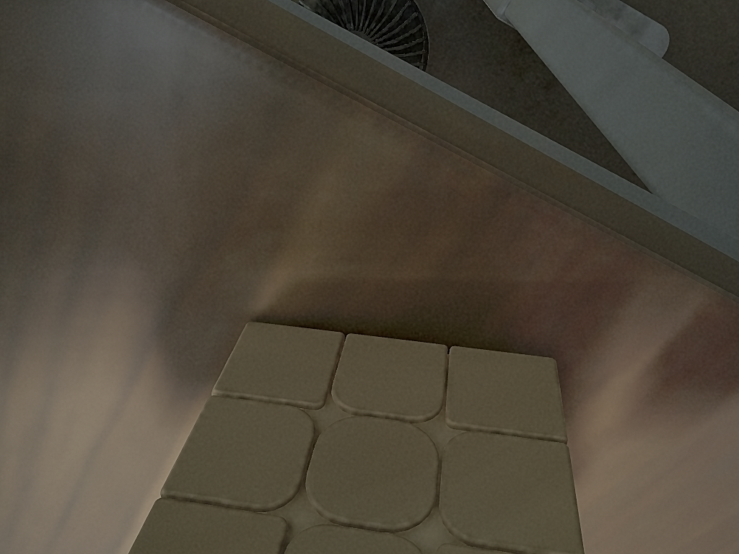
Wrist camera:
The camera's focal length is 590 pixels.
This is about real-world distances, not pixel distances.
Prompt: Give me the direct distance from pixel 720,513 to pixel 295,386. Answer in a sentence.
Response: Pixel 295,386 lies at a distance from pixel 720,513 of about 11 centimetres.

Prompt: Please determine how far apart pixel 467,50 and pixel 608,7 are. Tell me briefly.
Response: The estimated distance from pixel 608,7 to pixel 467,50 is 21 centimetres.

Prompt: Check: pixel 608,7 nearer than 200 centimetres to camera? Yes or no?
Response: yes

Prompt: Quick one: depth of pixel 644,232? Tell me briefly.
Response: The depth of pixel 644,232 is 10 centimetres.

Prompt: Is pixel 737,461 farther from the camera than pixel 95,158, or is it the other way around? Answer in a sentence.
Response: In this photo, of pixel 737,461 and pixel 95,158, the more distant one is pixel 737,461.

Prompt: Which is farther from the spot the photo was taken from, pixel 295,386 or pixel 720,513? Answer in a sentence.
Response: Out of pixel 295,386 and pixel 720,513, the one further from the camera is pixel 720,513.

Prompt: is the camera less than 43 centimetres away from pixel 467,50
Yes or no?
Response: no

